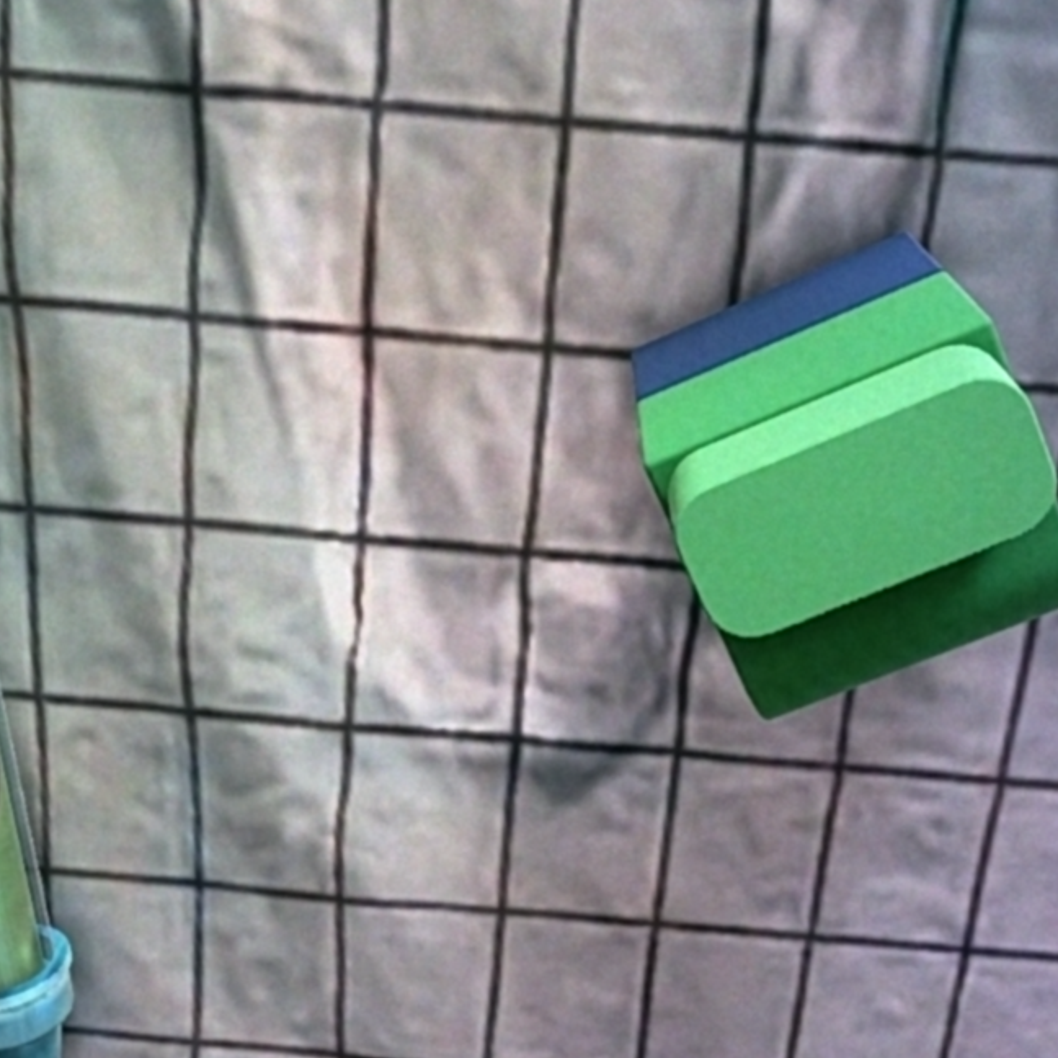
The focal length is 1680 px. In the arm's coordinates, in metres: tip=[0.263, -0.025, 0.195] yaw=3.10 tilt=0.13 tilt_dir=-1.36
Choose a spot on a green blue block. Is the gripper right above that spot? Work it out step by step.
Green blue block: at (789, 492)
Where the gripper would land: (589, 144)
Error right in the picture ≈ 0.032 m
Error up in the picture ≈ -0.041 m
Picture right, in the arm's axes = (cos(yaw), sin(yaw)) = (cos(3.10), sin(3.10)) = (-0.999, 0.042)
Picture up, in the arm's axes = (-sin(yaw), cos(yaw)) = (-0.042, -0.999)
Move = error right × picture right + error up × picture up = 0.032 × (-0.999, 0.042) + (-0.041) × (-0.042, -0.999) = (-0.030, 0.042) m
Target = tip + move = (0.263, -0.025) + (-0.030, 0.042) = (0.233, 0.017) m
Length of the move = √((-0.030)² + 0.042²) = 0.052 m
Lined up (within 0.02 m)? 0.052 ≥ 0.02, so no
